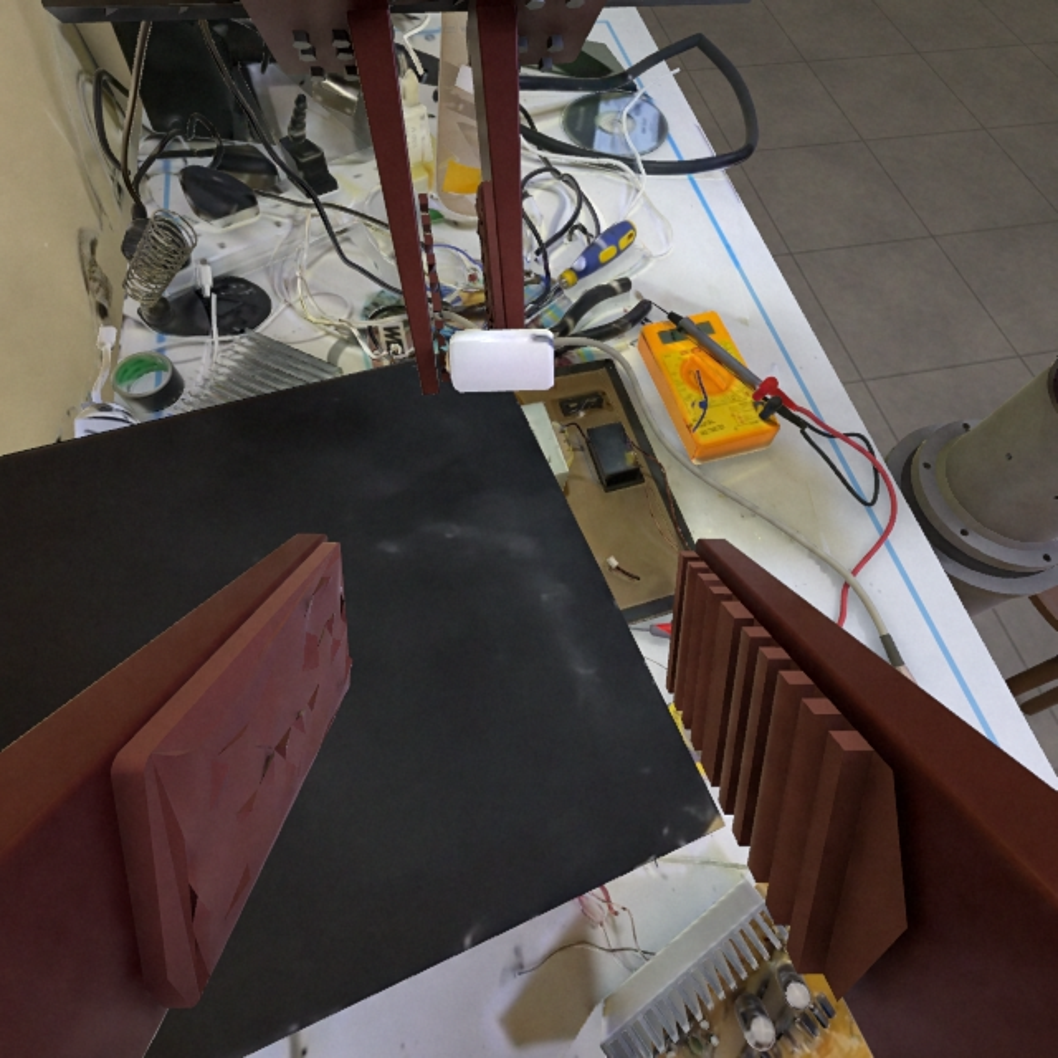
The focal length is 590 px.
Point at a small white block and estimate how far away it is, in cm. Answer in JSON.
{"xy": [518, 364], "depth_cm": 11.7}
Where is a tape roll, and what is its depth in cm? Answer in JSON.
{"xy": [124, 376], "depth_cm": 47.5}
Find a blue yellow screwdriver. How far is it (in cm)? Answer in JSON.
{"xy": [622, 237], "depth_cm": 55.3}
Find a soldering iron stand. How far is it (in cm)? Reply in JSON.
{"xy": [185, 309], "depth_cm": 51.6}
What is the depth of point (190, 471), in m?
0.178
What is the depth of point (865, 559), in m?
0.440
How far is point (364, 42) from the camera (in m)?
0.118
